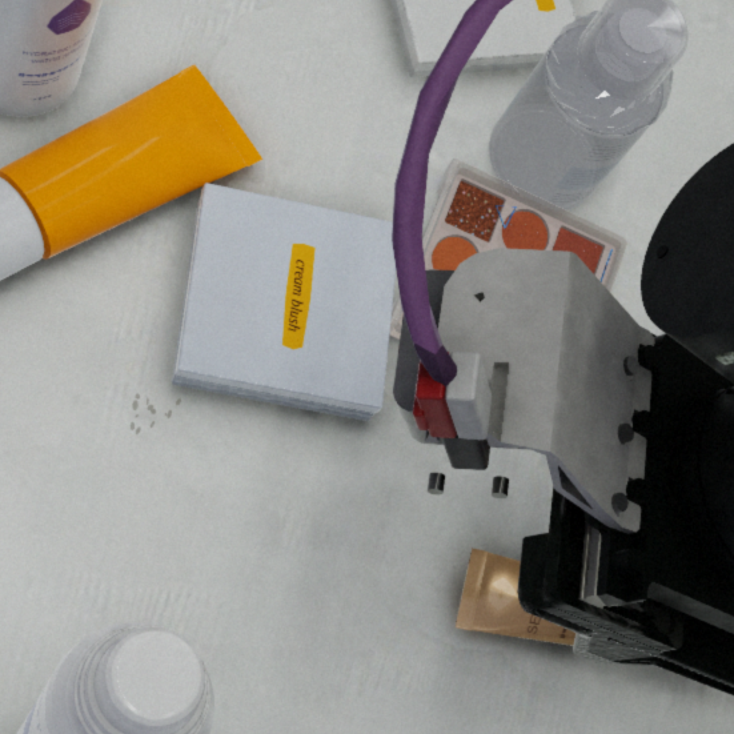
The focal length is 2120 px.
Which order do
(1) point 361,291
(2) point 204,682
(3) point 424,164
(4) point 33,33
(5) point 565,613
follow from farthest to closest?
(1) point 361,291, (4) point 33,33, (5) point 565,613, (2) point 204,682, (3) point 424,164

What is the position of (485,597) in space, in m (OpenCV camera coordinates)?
(0.040, 0.078, 0.724)

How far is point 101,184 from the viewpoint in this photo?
0.723 meters

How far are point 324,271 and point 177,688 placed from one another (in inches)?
9.32

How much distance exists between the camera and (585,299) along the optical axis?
1.835ft

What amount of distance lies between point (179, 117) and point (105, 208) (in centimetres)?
4.8

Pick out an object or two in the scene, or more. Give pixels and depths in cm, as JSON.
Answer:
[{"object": "white bottle", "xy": [25, 44], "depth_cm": 69.9}, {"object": "white square compact", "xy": [271, 321], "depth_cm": 72.8}, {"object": "orange tube", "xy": [71, 207], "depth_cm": 71.6}, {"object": "translucent grey bottle", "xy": [566, 144], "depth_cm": 74.4}]

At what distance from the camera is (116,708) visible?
53.2cm

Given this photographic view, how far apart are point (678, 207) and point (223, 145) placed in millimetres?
276

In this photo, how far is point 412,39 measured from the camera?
0.788m

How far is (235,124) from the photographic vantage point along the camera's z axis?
761 millimetres

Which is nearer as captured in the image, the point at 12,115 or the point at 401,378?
the point at 401,378

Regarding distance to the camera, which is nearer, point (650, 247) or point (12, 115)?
point (650, 247)

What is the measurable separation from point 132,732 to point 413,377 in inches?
4.53

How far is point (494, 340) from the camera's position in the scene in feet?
1.798

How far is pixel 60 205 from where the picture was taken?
0.714 meters

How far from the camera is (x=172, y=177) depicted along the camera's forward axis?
0.739 m

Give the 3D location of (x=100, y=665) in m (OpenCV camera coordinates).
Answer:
(-0.067, 0.075, 0.540)
